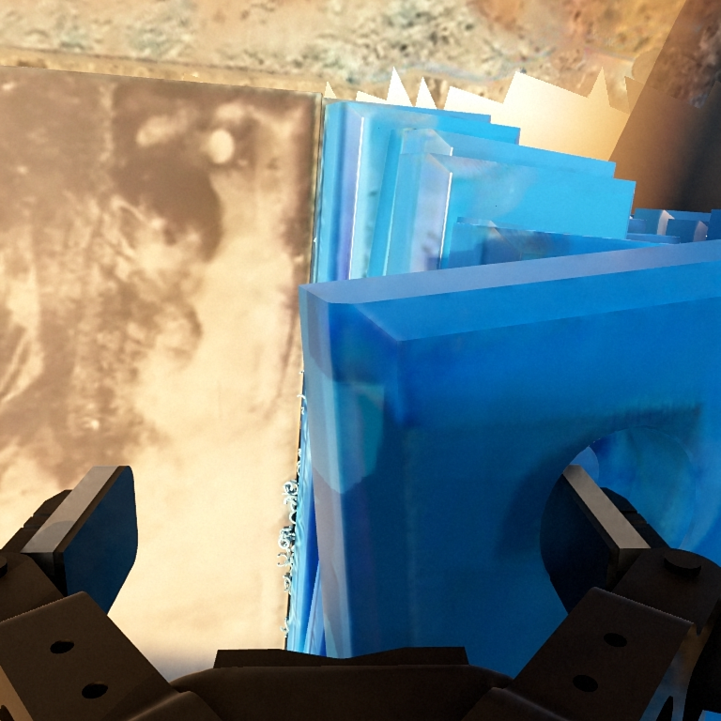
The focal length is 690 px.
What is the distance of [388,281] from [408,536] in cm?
5.0

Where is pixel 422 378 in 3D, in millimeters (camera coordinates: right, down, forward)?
(11, 3, 119)

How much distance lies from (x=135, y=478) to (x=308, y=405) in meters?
0.273

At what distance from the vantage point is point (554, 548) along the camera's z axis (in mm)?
138

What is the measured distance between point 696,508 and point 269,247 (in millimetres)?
284

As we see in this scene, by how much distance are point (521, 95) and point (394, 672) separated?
1.434 feet

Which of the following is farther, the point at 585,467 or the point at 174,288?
the point at 174,288

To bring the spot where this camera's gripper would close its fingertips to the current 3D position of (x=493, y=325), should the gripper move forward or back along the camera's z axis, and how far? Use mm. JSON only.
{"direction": "back", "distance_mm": 31}

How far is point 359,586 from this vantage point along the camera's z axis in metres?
0.134

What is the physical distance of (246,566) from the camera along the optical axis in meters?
0.430

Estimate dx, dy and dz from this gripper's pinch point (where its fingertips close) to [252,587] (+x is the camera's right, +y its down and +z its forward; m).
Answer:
(-0.063, 0.113, 0.283)

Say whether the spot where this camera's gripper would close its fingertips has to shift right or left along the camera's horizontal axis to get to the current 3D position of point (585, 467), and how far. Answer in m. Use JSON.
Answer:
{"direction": "right", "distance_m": 0.059}

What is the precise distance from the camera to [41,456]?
0.363 meters

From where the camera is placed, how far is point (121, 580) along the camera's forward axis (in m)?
0.136

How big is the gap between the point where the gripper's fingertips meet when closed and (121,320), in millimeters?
248

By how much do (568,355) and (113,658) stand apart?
9.0 centimetres

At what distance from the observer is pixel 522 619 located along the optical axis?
5.51 inches

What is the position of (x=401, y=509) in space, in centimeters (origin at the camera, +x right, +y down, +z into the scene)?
(0.7, 2.7, 12.5)

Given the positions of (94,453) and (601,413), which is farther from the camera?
(94,453)

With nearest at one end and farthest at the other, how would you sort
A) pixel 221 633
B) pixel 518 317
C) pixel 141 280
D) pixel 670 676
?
pixel 670 676, pixel 518 317, pixel 141 280, pixel 221 633

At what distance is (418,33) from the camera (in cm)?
41.4

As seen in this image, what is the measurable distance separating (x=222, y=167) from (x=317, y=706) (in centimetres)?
32.9

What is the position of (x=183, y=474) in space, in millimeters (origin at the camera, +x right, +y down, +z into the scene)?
(-102, 65, 398)

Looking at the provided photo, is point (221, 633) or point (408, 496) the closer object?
point (408, 496)

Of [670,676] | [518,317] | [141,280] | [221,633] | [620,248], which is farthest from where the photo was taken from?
[221,633]

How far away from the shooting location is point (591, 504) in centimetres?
12.5

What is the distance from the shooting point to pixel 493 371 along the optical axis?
124mm
